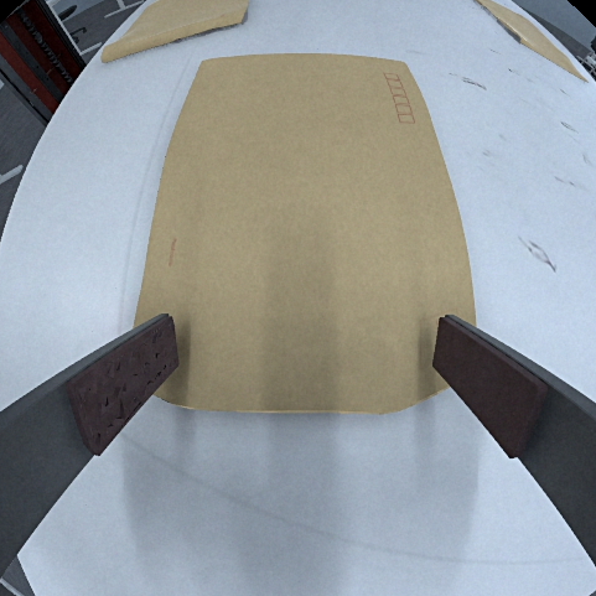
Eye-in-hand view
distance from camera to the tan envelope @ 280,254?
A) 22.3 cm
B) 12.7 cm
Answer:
B)
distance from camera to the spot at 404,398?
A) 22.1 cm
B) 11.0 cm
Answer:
B)
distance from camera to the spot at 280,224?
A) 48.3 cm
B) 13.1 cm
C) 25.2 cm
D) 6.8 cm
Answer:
B)
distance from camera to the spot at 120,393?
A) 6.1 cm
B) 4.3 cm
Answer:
A)
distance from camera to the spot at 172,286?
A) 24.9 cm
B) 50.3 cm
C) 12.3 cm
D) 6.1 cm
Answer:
C)
